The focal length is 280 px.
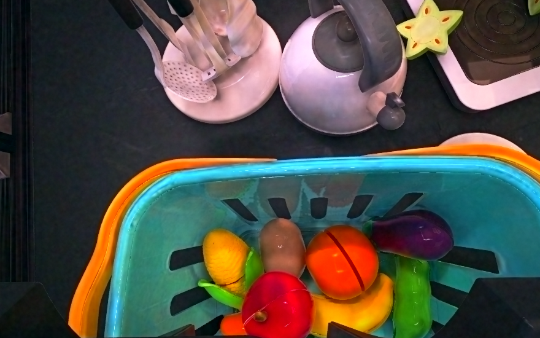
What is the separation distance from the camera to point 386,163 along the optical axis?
0.148m

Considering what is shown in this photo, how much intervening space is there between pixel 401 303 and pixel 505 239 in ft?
0.324

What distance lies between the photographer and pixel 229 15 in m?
0.232

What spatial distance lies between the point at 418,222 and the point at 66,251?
34.4cm

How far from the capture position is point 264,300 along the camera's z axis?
20.2 centimetres

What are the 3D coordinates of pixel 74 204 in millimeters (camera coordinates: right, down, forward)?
(-215, 39, 318)

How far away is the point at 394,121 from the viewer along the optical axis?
0.716 ft

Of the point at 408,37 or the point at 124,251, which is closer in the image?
the point at 124,251

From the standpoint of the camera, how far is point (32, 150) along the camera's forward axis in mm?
340

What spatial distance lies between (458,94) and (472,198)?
0.392 feet

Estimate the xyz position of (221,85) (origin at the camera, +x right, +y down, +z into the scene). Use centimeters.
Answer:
(-5.1, -9.0, 30.2)

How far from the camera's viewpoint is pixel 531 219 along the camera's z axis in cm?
14.5

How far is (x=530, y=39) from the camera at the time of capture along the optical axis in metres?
0.244

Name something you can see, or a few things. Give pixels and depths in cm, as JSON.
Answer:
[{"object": "toy eggplant", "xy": [429, 240], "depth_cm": 19.2}, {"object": "red apple", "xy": [294, 306], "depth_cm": 19.4}, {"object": "toy kettle", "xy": [318, 110], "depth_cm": 25.1}, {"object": "toy pea pod", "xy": [410, 310], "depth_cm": 22.2}, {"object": "toy skimmer", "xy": [191, 86], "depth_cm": 28.2}]

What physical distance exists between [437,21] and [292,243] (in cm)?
22.0

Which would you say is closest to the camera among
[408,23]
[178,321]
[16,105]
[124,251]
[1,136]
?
[124,251]

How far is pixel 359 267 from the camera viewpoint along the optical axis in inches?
8.31

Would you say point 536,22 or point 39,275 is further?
point 39,275
